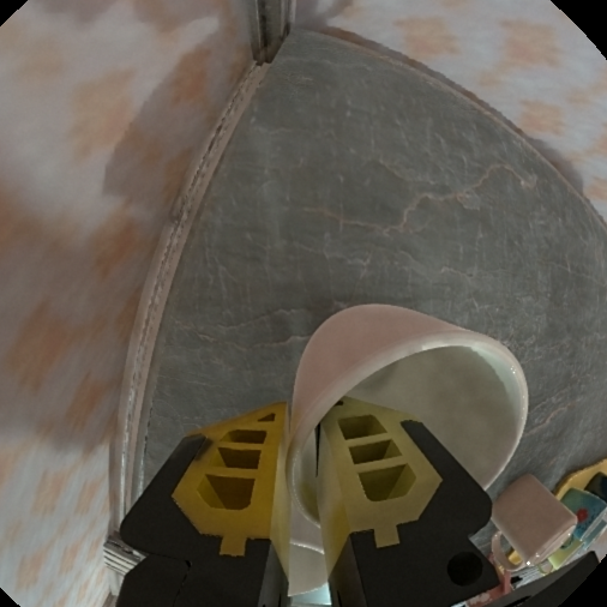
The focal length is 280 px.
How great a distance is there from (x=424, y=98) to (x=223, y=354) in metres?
0.28

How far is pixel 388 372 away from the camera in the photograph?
0.16 m

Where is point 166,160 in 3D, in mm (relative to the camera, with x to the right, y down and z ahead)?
(-110, -118, 186)

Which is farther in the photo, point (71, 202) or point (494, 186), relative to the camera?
point (494, 186)

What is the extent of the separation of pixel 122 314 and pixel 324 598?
49.7 cm

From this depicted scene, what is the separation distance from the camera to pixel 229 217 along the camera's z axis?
192 millimetres

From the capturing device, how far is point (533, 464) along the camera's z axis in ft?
0.81

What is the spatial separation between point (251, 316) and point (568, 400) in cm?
41.9

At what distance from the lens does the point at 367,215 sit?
0.20 m

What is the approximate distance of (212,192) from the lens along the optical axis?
189mm

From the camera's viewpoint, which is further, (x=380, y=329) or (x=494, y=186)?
(x=494, y=186)

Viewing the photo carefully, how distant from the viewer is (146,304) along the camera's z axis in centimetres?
24.1

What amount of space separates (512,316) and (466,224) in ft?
0.33

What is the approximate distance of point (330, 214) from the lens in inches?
7.72

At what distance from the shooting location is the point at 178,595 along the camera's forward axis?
0.02 m

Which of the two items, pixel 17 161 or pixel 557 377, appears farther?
pixel 557 377

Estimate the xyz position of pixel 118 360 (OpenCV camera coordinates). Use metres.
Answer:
(-0.182, 0.056, 0.227)
